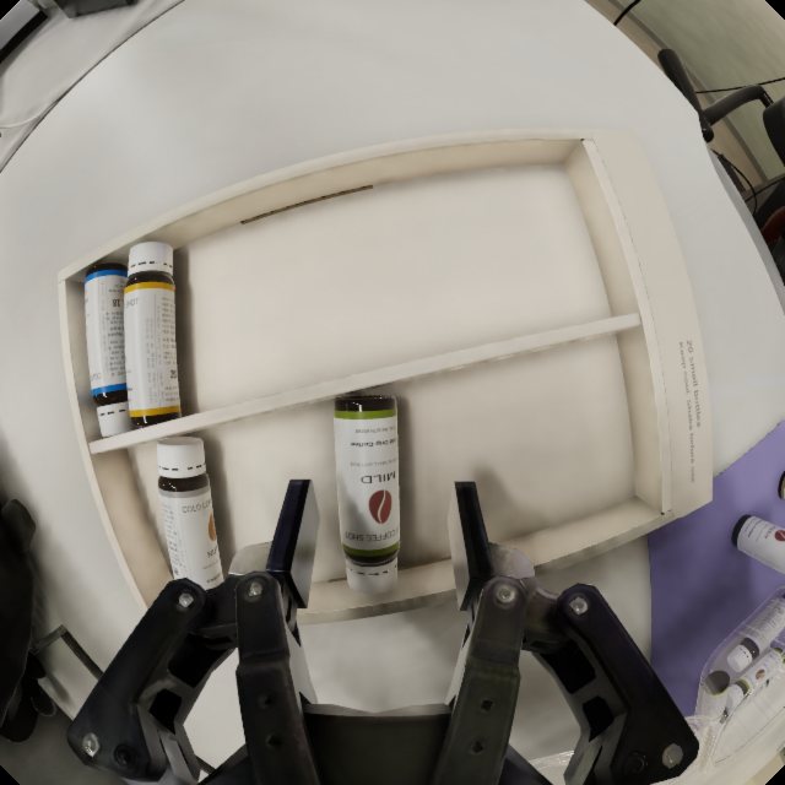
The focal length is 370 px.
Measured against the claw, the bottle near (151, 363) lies left.
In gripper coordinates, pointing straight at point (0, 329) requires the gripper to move up.
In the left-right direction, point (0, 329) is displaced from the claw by 0.266 meters to the left.
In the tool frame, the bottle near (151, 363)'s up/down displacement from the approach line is 0.038 meters up.
